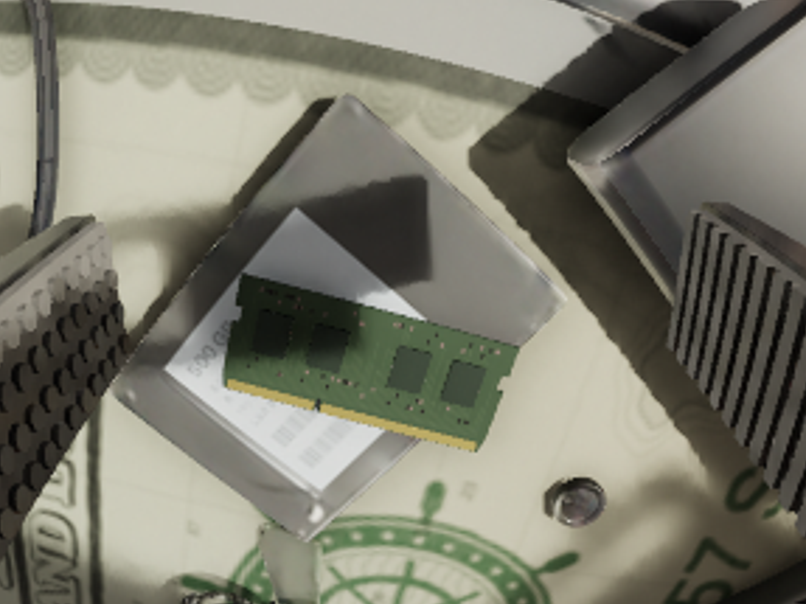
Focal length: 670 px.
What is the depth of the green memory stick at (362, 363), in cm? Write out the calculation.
Actual size: about 6.7 cm
Edge pixels: (230, 329), (499, 399)
Size in pixels = sqrt((499 - 230)^2 + (399 - 329)^2) = 278 px
Distance from the camera = focal length * actual size / size in pixels = 670 * 6.7 / 278 = 16.1 cm
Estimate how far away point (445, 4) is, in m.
0.134
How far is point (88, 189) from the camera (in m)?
0.154
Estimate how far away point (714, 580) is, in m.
0.201
